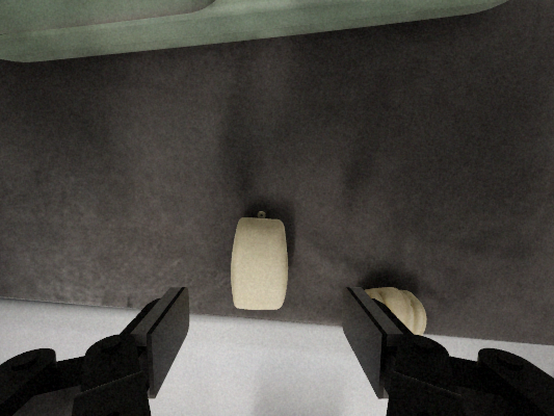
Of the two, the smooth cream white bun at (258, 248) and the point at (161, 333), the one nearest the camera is the point at (161, 333).
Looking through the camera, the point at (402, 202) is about 0.201 metres away.
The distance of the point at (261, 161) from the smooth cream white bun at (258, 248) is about 0.068 metres.
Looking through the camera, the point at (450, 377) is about 0.062 metres away.
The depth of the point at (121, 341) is 0.069 metres.
